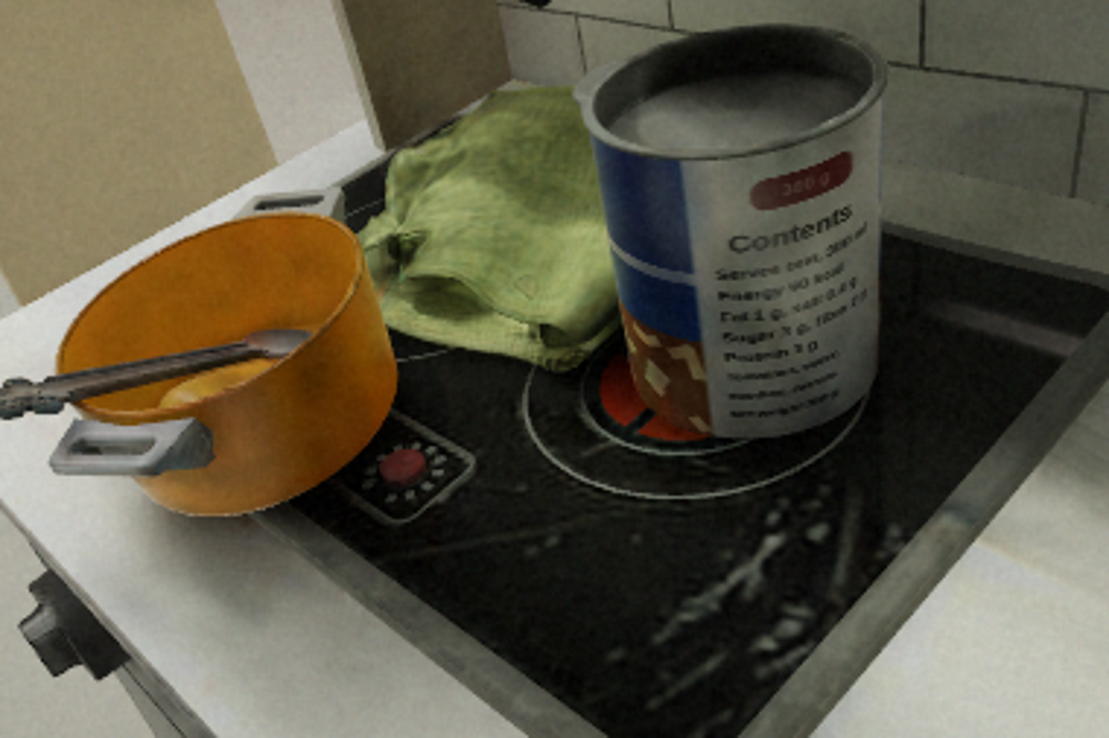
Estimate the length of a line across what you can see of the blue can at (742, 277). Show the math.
Physical size ≈ 6.0 cm
Endpoints: (619, 295), (880, 258)
Size in pixels = √((880 − 619)² + (295 − 258)²) = 264 px
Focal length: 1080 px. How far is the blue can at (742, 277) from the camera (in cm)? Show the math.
Depth = focal length × physical size ÷ size in pixels = 1080 × 6.0 ÷ 264 = 24.5 cm
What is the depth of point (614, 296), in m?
0.293
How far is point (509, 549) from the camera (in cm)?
25.2
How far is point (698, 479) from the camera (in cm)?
25.7
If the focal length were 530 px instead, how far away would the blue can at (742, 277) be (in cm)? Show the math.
Depth = focal length × physical size ÷ size in pixels = 530 × 6.0 ÷ 264 = 12.0 cm
